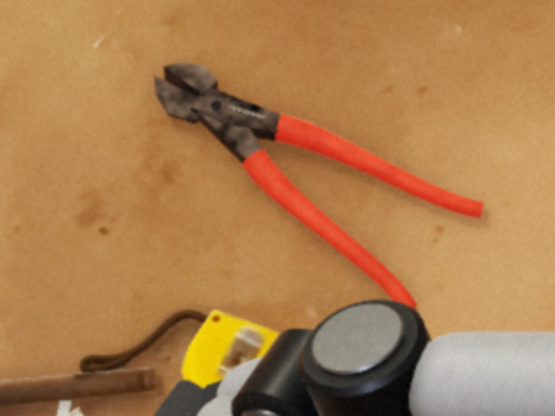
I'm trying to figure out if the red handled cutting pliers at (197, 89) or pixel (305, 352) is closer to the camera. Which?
In this photo, of the red handled cutting pliers at (197, 89) and pixel (305, 352), the one closer to the camera is pixel (305, 352).

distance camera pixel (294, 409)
The distance from the camera to pixel (294, 409) is 1.12 metres.

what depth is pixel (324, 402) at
Pixel (324, 402) has a depth from the camera of 1.09 metres.

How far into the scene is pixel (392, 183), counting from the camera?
The distance between the lens and pixel (392, 183) is 1.43 metres.

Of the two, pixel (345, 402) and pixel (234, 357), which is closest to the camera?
Between pixel (345, 402) and pixel (234, 357), the lens is nearest to pixel (345, 402).

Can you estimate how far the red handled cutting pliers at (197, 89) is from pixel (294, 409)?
The direct distance between pixel (294, 409) and the red handled cutting pliers at (197, 89) works out to 0.37 metres.

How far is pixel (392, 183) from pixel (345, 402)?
The 3D distance between pixel (392, 183) and pixel (345, 402) comes to 0.37 metres.

